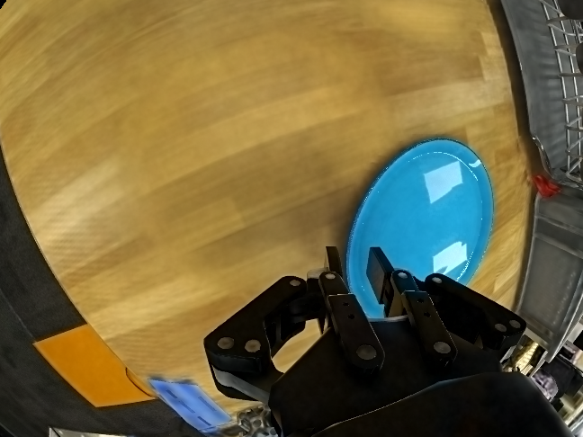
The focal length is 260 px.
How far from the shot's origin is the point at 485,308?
8.6 centimetres

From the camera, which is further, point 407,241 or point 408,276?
point 407,241

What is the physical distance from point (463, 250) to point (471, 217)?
3.6 centimetres

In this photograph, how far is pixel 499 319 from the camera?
0.252ft

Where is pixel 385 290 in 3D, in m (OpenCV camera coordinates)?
(0.051, 0.040, 0.130)

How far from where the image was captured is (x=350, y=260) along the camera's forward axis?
0.595 feet

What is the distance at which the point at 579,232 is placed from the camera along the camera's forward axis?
0.17 m

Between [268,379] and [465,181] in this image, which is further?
[465,181]

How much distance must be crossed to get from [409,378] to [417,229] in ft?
0.52

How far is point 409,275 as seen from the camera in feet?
0.40

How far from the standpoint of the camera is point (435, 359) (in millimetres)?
62

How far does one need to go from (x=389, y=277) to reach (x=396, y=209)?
0.07m

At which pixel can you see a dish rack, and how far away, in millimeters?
[551,84], 172 millimeters

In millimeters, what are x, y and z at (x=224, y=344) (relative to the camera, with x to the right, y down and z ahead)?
(-23, 42, 77)

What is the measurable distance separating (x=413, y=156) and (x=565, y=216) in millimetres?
262

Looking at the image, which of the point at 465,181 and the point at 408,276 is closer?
the point at 408,276

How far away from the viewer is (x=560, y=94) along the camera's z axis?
0.586 feet

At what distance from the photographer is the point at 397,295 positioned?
0.356 ft
